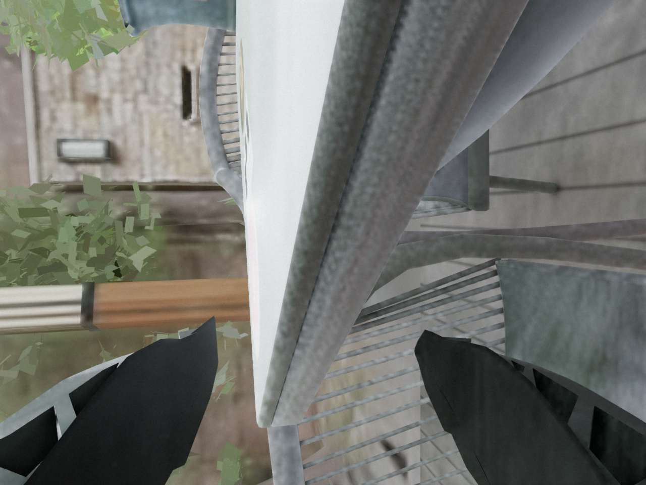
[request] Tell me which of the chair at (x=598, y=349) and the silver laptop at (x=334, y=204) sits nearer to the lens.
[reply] The silver laptop.
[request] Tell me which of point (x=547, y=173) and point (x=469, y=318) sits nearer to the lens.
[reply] Point (x=469, y=318).
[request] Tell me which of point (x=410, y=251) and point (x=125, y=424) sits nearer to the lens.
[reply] Point (x=125, y=424).
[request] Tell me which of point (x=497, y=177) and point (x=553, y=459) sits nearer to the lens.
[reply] Point (x=553, y=459).
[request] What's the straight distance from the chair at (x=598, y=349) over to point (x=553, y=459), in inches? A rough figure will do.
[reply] 18 inches.
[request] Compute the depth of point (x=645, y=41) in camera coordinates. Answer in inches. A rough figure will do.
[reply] 35 inches.
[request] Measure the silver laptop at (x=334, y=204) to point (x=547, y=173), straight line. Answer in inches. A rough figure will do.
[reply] 47 inches.
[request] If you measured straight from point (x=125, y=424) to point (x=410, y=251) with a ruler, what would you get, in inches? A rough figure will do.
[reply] 21 inches.
